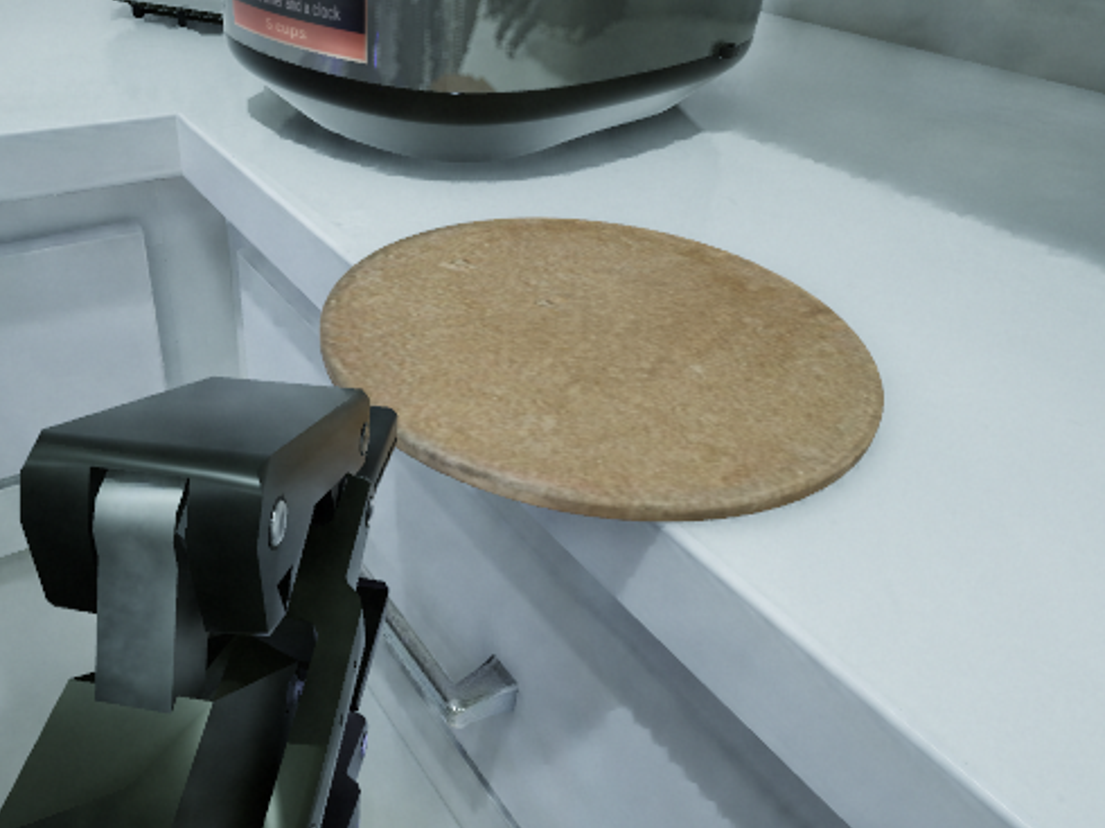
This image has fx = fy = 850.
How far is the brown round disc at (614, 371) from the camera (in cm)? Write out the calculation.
Real size: about 17.7 cm
Opposite edges: (320, 322), (881, 416)
Apparent size = sqrt((881 - 320)^2 + (416 - 322)^2) = 569 px
Distance from the camera = focal length * real size / apparent size = 850 * 17.7 / 569 = 26.4 cm
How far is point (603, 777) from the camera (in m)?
0.315
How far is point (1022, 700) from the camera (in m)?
0.178
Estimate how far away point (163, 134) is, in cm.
48.4
